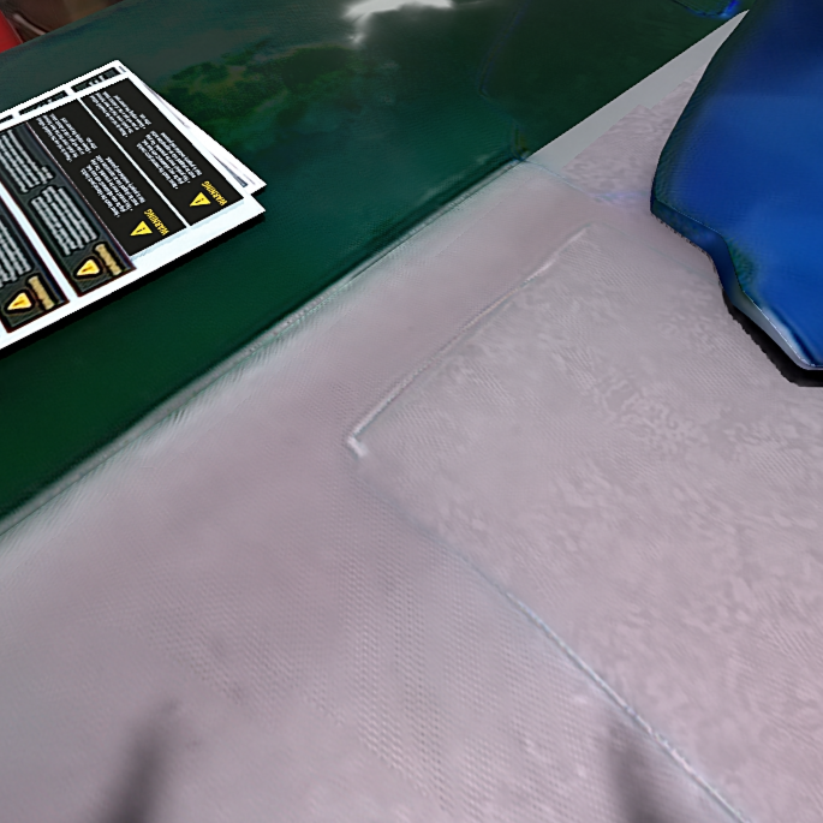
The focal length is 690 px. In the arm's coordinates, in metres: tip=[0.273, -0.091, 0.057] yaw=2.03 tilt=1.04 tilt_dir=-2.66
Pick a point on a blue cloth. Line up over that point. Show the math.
Blue cloth: at (791, 124)
Going straight down, the gripper lands at: (399, 672)
Gap right in the picture: about 0.150 m
Gap up in the picture: about 0.186 m
Picture right, in the arm's axes = (cos(yaw), sin(yaw)) = (cos(2.03), sin(2.03)) = (-0.443, 0.896)
Picture up, in the arm's axes = (-sin(yaw), cos(yaw)) = (-0.896, -0.443)
Move = gap right * picture right + gap up * picture up = 0.150 * (-0.443, 0.896) + 0.186 * (-0.896, -0.443) = (-0.233, 0.052) m
Target = tip + move = (0.273, -0.091) + (-0.233, 0.052) = (0.040, -0.039) m
Distance to move = sqrt((-0.233)^2 + 0.052^2) = 0.239 m
Lined up to begin with (within 0.02 m)? 0.239 >= 0.02, so no
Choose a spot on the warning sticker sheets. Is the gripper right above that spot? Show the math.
Warning sticker sheets: at (189, 197)
Going straight down, the gripper lands at: (399, 672)
Gap right in the picture: about -0.086 m
Gap up in the picture: about 0.184 m
Picture right, in the arm's axes = (cos(yaw), sin(yaw)) = (cos(2.03), sin(2.03)) = (-0.443, 0.896)
Picture up, in the arm's axes = (-sin(yaw), cos(yaw)) = (-0.896, -0.443)
Move = gap right * picture right + gap up * picture up = -0.086 * (-0.443, 0.896) + 0.184 * (-0.896, -0.443) = (-0.127, -0.159) m
Target = tip + move = (0.273, -0.091) + (-0.127, -0.159) = (0.146, -0.250) m
Distance to move = sqrt((-0.127)^2 + (-0.159)^2) = 0.203 m
Lined up (within 0.02 m)? 0.203 >= 0.02, so no
